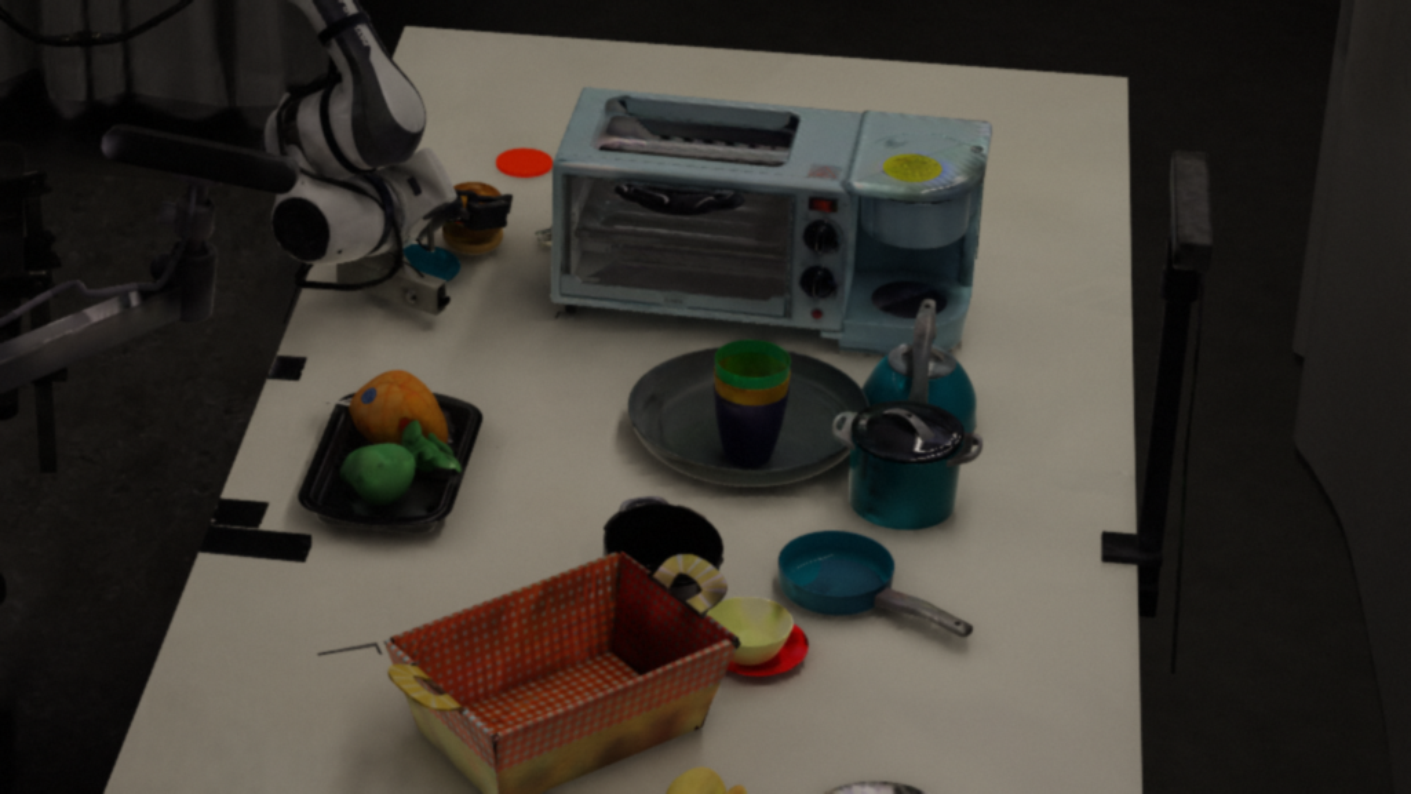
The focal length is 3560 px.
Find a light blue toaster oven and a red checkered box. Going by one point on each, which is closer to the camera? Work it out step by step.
Light blue toaster oven: pixel (788, 195), depth ≈ 375.0 cm
Red checkered box: pixel (538, 723), depth ≈ 308.4 cm
Comparison: 308.4 < 375.0
Closer: red checkered box
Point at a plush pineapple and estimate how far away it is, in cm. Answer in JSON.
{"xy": [400, 414], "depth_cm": 359.0}
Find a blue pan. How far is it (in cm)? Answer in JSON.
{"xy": [845, 579], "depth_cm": 346.5}
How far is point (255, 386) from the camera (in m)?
5.241
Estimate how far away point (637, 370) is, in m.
3.801
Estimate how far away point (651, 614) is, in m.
3.284
